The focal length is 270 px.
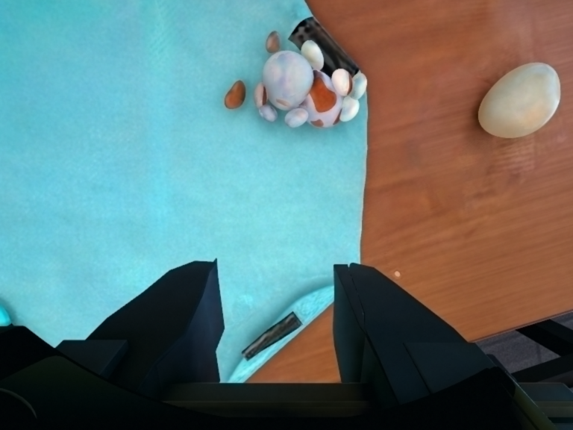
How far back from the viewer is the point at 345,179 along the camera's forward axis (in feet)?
0.649

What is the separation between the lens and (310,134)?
19.2cm

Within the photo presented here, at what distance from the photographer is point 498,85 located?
0.183 m

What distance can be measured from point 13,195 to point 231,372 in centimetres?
19.4

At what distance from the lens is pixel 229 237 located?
0.640 ft

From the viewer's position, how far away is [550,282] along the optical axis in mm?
228

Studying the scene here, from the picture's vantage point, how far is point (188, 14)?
0.575ft

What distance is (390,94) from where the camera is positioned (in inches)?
7.75

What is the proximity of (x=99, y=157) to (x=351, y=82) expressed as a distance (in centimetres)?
17.1

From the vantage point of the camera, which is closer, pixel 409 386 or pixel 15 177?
pixel 409 386

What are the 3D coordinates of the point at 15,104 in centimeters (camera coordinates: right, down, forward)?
(-17.2, -7.0, 17.2)

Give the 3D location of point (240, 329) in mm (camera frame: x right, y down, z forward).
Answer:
(-35, 86, 204)

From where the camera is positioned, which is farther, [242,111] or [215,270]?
[242,111]

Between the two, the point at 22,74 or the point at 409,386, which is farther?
the point at 22,74

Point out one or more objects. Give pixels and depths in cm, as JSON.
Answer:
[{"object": "white rounded ovoid", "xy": [528, 99], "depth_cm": 16.9}]

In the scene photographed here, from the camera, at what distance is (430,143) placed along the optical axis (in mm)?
204

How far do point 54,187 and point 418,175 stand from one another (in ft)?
0.843

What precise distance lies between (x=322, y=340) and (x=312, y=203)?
11.0 centimetres
